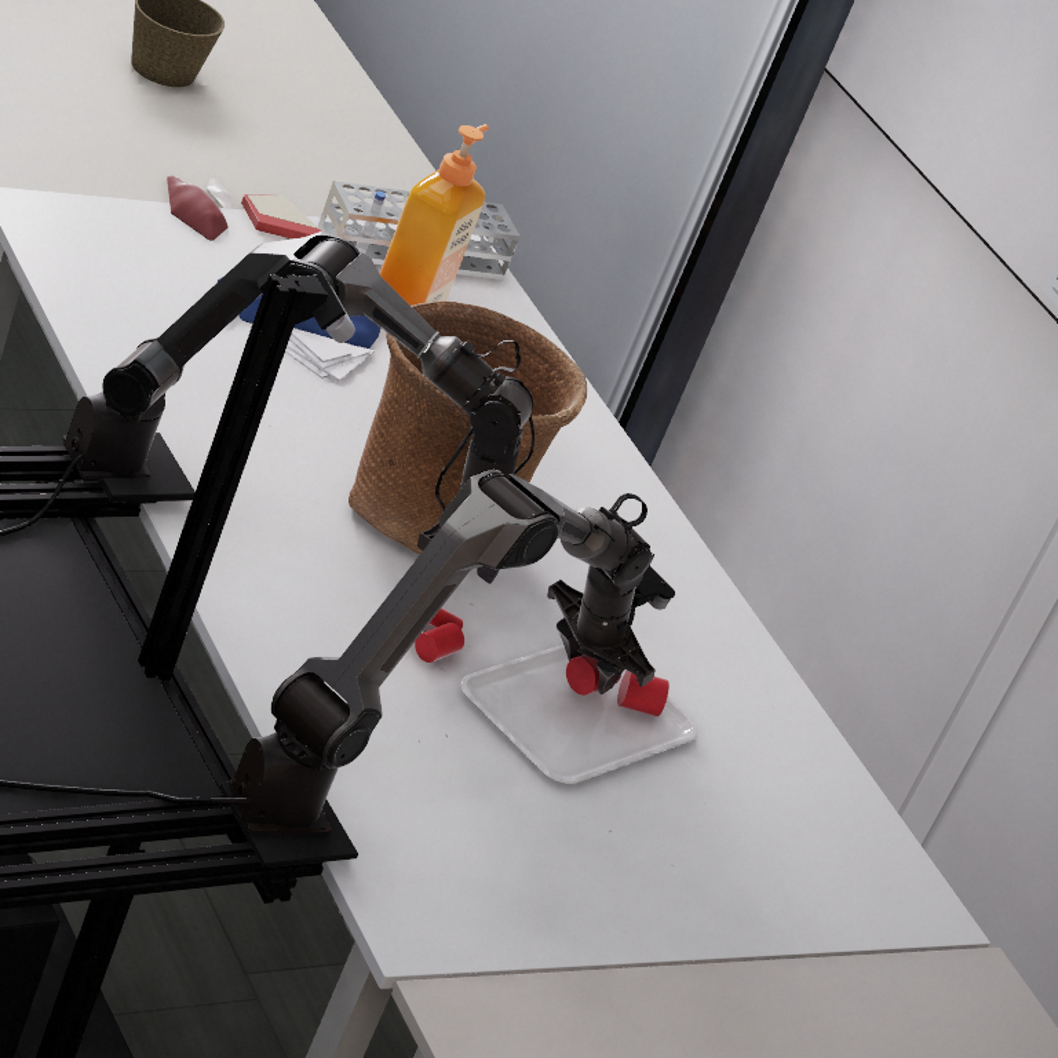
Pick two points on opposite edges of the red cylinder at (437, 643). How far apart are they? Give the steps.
Physical span ≈ 5.9 cm
Edge pixels: (416, 652), (462, 633)
Apparent span = √((462 − 416)² + (652 − 633)²) = 50 px
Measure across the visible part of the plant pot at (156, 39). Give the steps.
Physical span ≈ 12.6 cm
Edge pixels: (132, 43), (216, 43)
Apparent span = 216 − 132 = 84 px
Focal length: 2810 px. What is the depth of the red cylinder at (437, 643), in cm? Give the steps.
Depth = focal length × physical span / apparent span = 2810 × 5.9 / 50 = 331.6 cm
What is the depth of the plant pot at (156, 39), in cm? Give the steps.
Depth = focal length × physical span / apparent span = 2810 × 12.6 / 84 = 421.5 cm
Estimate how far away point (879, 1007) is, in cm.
307.0
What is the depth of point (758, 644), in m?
3.561
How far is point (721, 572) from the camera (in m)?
3.667
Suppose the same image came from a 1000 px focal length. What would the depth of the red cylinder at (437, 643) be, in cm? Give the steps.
Depth = focal length × physical span / apparent span = 1000 × 5.9 / 50 = 118.0 cm
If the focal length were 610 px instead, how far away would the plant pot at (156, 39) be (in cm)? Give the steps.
Depth = focal length × physical span / apparent span = 610 × 12.6 / 84 = 91.5 cm
